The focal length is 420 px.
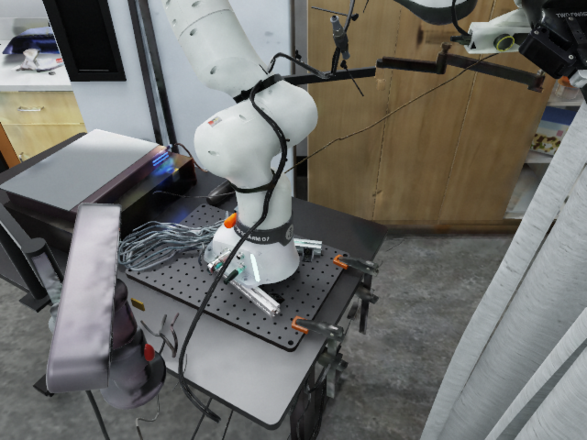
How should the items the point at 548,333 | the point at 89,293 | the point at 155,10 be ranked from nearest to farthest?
1. the point at 89,293
2. the point at 548,333
3. the point at 155,10

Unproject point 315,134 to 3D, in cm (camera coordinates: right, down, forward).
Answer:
(9.6, -38.0, 185.9)

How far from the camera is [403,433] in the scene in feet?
4.85

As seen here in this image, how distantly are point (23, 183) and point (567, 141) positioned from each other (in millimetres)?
1154

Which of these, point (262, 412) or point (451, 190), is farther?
point (451, 190)

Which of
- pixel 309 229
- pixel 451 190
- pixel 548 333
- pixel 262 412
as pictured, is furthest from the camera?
pixel 451 190

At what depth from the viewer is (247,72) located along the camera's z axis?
2.333 ft

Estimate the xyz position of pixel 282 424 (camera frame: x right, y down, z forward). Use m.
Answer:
(-0.038, 0.739, 1.511)

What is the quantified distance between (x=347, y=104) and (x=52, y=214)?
1.20 m

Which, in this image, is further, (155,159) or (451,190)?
(451,190)

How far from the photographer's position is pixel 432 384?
161.5cm

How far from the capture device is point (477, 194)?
80.39 inches

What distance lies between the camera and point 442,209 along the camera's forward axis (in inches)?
82.83

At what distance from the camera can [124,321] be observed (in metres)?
0.35

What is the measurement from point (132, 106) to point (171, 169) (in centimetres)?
62.4

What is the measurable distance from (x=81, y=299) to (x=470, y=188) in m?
2.01

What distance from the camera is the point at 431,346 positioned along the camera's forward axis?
1.75 m

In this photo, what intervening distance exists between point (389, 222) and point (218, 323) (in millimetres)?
1480

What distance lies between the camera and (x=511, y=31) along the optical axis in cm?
58.0

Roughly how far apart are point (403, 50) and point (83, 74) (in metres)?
1.21

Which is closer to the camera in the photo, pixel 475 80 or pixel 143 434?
pixel 143 434

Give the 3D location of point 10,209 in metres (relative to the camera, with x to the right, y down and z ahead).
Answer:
(-0.717, -0.027, 1.061)

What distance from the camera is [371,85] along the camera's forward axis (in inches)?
67.45
